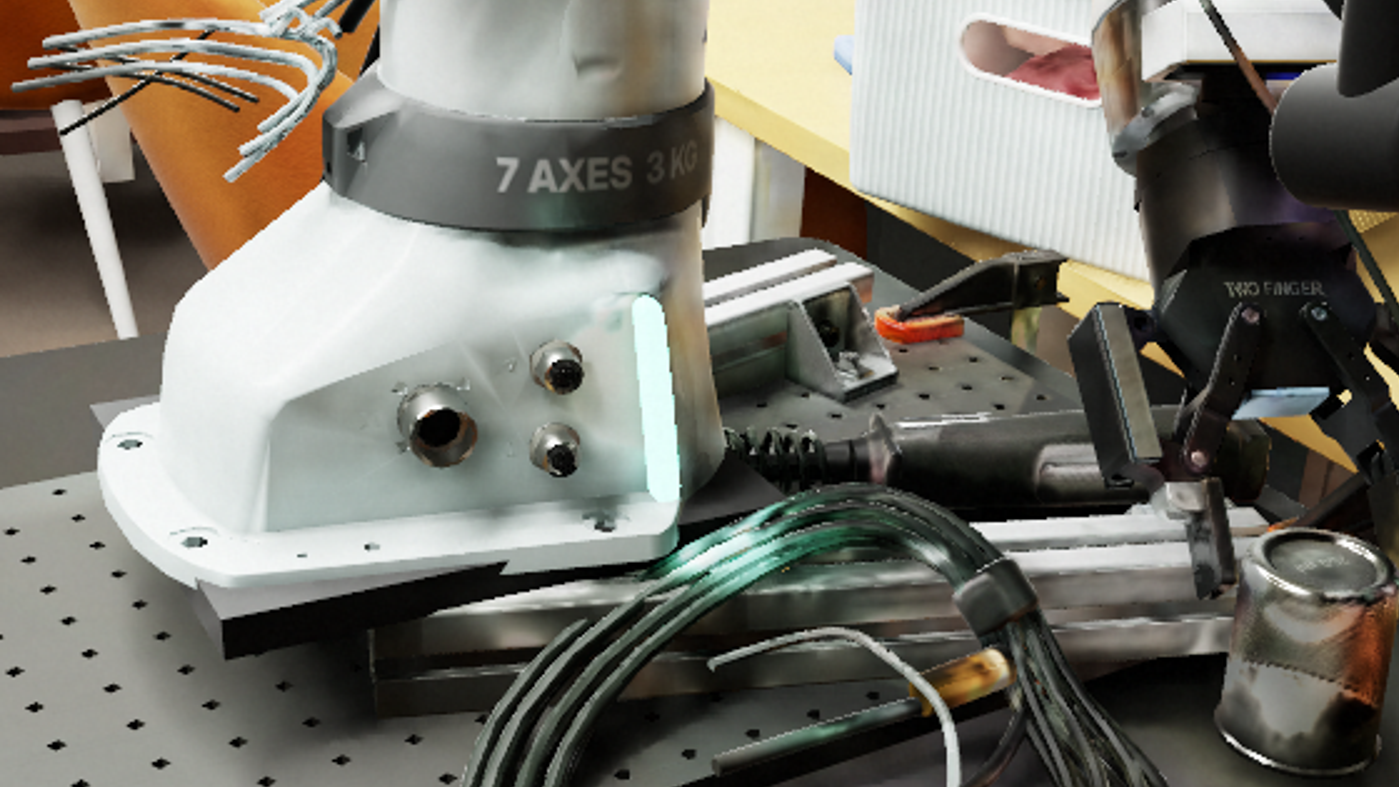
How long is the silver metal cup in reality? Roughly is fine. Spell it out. Nine centimetres.
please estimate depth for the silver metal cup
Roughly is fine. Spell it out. Sixty-seven centimetres.
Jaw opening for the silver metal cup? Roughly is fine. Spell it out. Five centimetres.
